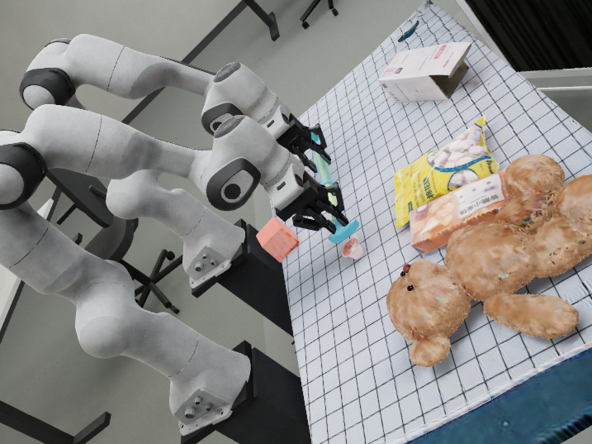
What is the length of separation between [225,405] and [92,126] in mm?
641

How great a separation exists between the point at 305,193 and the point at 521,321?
0.473 m

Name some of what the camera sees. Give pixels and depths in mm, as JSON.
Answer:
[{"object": "white light bulb box", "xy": [411, 80], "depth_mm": 1506}, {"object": "brown teddy bear", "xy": [538, 241], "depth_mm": 959}, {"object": "orange red cube", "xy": [270, 240], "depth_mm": 1541}]

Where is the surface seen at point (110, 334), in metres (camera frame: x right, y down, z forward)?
(-0.333, 0.201, 1.122)

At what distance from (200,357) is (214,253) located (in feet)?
1.550

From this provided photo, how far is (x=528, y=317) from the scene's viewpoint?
0.902 meters

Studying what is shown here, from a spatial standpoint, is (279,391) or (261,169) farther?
(279,391)

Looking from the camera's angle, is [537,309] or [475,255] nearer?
[537,309]

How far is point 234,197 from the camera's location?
3.912 feet

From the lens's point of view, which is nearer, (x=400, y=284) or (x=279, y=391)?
(x=400, y=284)

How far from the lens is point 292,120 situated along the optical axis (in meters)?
1.439

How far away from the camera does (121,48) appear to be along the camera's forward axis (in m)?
1.397

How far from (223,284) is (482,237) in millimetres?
938

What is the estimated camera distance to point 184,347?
4.180 ft

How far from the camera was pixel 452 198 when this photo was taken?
1185 mm

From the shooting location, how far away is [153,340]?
1227mm

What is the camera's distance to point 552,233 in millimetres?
948

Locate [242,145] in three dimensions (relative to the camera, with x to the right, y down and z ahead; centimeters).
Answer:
(-10.1, -14.3, 117.6)
